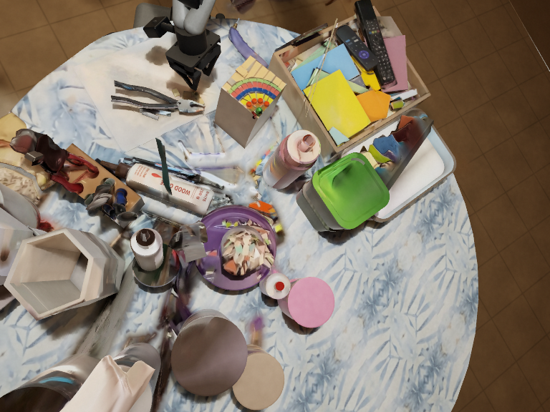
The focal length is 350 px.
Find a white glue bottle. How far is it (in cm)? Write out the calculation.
Location: (199, 199)
Edges: (100, 161), (210, 204)
Apparent size = √((210 − 100)² + (204 − 161)²) = 118 px
Real size ≈ 25.5 cm
Distance from the camera = focal length × real size / apparent size = 350 × 25.5 / 118 = 75.6 cm
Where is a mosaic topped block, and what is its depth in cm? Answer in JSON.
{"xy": [238, 116], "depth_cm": 76.4}
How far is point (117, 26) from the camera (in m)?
1.65
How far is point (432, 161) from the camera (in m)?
0.93
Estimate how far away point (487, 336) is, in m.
1.79
